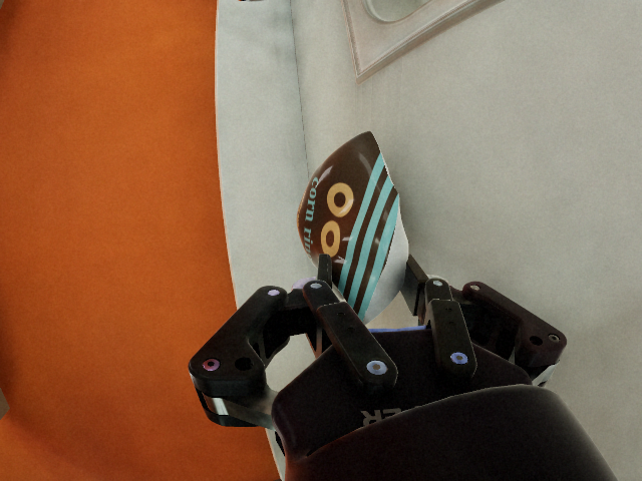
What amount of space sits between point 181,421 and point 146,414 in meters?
0.05

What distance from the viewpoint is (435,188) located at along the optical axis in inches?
6.88

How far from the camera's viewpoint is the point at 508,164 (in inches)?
4.93

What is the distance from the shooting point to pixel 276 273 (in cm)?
32.8

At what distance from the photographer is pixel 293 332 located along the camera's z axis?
0.400ft

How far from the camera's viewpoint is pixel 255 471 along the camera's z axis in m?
0.34

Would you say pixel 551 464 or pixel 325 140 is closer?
pixel 551 464

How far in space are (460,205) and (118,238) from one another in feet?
1.06

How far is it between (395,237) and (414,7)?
0.25 m

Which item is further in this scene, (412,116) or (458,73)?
(412,116)

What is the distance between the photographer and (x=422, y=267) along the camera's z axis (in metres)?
0.20

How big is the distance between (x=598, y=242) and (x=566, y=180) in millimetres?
32

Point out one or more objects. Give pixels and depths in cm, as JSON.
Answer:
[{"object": "snack bag", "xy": [345, 196], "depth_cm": 16.4}]

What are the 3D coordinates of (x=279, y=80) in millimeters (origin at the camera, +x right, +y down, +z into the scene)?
(-52, -199, 318)

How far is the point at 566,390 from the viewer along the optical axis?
98 mm

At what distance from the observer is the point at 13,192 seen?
0.19 metres

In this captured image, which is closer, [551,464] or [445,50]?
[551,464]

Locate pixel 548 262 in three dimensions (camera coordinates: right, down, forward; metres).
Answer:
(0.112, 0.011, 0.112)
